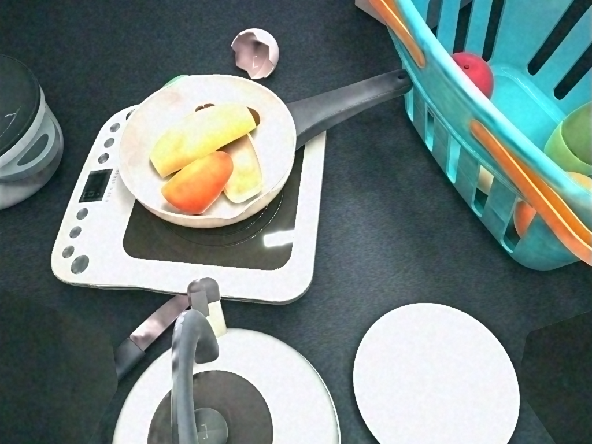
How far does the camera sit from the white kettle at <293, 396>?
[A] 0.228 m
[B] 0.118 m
[A] 0.228 m
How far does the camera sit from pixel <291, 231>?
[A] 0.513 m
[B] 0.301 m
[B] 0.301 m
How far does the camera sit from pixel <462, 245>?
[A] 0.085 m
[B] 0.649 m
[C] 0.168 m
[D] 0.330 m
[D] 0.330 m
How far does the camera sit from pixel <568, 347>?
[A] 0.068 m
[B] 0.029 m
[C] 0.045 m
[A] 0.068 m
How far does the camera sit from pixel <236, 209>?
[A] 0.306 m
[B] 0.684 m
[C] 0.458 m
[A] 0.306 m
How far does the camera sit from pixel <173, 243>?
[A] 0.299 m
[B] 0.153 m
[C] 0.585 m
[A] 0.299 m
